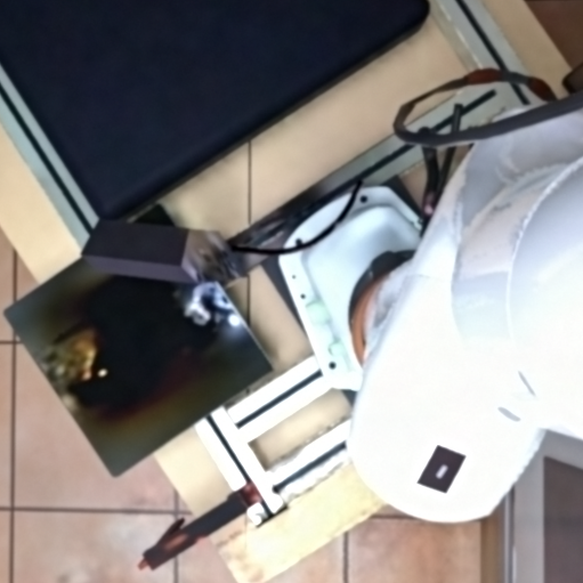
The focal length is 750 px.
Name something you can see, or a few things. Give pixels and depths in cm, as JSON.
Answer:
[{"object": "flat square dark panel", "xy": [176, 338], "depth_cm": 75.6}, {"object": "black cable", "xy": [262, 252], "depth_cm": 62.2}, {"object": "dark grey block", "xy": [130, 245], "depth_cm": 65.0}]

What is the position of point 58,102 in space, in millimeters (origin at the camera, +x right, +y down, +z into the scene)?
(-234, -190, 755)

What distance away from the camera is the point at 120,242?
657 mm

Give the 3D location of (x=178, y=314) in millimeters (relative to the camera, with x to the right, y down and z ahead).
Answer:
(-115, 23, 758)

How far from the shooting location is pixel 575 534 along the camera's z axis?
3.205ft

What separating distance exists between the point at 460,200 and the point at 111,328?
454 mm

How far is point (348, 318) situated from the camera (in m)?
0.683

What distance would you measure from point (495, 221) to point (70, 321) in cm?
54.8

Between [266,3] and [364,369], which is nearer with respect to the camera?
[364,369]

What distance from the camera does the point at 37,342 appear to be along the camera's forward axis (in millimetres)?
753

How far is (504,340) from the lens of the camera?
26.9cm

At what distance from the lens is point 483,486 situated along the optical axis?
16.01 inches

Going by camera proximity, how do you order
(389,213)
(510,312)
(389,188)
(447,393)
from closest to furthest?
(510,312), (447,393), (389,213), (389,188)

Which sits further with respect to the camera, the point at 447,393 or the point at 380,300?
the point at 380,300

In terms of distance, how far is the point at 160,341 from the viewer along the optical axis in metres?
0.756

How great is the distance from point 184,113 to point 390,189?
0.225 metres

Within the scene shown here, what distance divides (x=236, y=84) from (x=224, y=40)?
46 mm

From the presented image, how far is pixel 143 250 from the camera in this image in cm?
64.1
